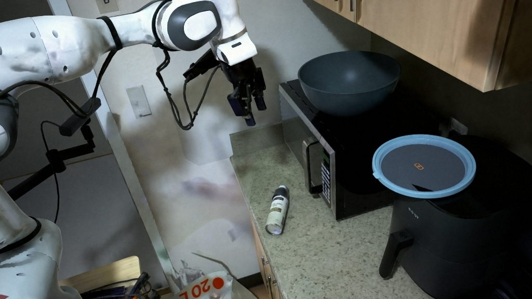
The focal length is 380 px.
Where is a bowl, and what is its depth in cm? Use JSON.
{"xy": [377, 76], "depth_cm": 120.3}
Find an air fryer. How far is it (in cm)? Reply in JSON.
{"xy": [426, 268], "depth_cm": 89.8}
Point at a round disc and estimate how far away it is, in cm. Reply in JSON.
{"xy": [448, 168], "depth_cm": 88.2}
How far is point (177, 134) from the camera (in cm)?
143.4
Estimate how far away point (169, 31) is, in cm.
72.3
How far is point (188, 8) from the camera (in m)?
0.721
